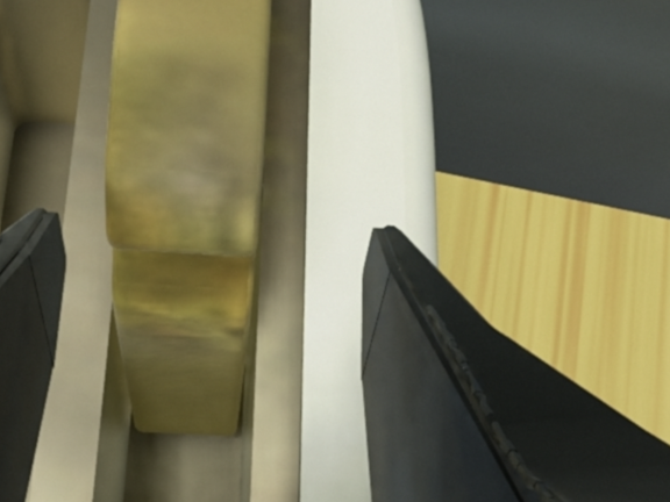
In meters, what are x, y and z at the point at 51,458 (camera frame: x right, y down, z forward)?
(-0.051, 0.037, 0.220)

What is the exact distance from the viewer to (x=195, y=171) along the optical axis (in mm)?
190

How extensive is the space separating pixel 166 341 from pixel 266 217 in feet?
0.105

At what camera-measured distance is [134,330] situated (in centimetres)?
22.7

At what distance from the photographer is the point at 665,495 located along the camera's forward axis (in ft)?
0.247

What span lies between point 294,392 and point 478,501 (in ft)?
0.466

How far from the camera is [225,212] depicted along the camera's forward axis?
0.194 meters

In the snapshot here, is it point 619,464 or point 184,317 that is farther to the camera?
point 184,317

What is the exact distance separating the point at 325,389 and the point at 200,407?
0.195ft

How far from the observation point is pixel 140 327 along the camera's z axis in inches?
8.85

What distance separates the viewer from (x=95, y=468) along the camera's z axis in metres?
0.221

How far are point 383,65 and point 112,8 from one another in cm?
6.0

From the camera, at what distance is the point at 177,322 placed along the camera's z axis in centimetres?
22.2

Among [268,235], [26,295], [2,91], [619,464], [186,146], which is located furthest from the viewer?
[2,91]

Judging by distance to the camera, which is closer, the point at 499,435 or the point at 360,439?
the point at 499,435

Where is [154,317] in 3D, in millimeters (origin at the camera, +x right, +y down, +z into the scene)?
(-33, 12, 220)

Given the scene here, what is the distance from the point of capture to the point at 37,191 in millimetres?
327
